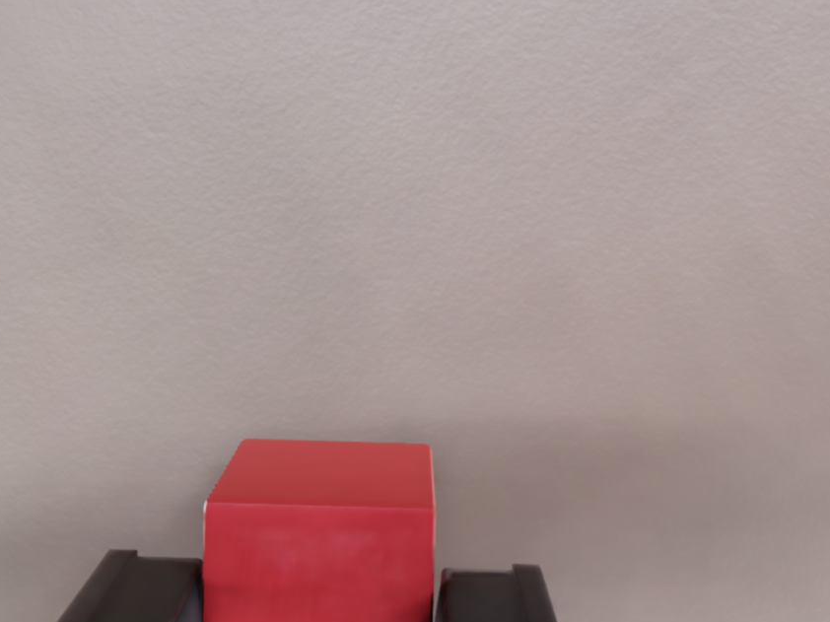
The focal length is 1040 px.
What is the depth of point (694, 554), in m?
0.22
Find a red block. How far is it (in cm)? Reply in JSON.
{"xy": [284, 512], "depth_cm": 15.4}
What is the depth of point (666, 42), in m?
0.21
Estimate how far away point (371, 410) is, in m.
0.22
